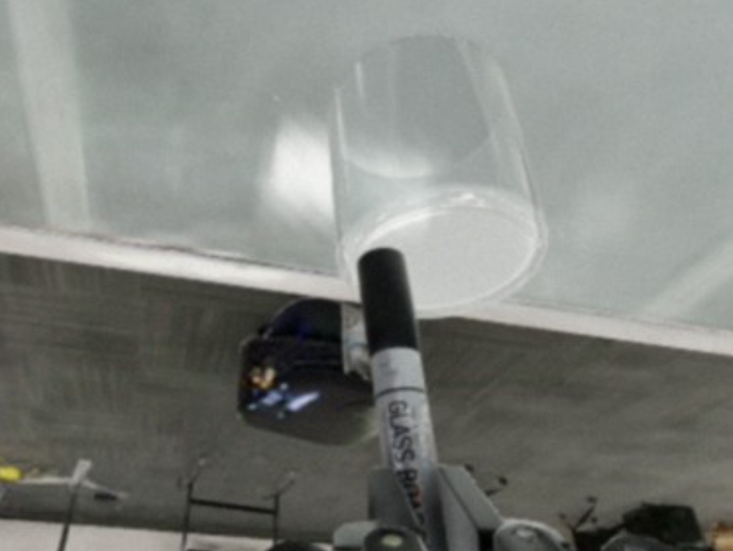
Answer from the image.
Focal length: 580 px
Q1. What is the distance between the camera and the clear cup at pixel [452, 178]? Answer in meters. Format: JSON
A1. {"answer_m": 0.195}

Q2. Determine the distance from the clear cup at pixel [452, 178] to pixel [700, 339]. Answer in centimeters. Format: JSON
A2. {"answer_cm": 35.3}

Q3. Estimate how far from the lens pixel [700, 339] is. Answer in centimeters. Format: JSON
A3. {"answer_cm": 46.4}

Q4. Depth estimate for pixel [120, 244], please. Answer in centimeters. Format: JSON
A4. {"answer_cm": 33.2}

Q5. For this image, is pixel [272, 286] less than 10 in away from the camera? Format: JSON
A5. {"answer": false}

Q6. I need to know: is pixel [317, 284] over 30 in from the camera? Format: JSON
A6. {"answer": false}

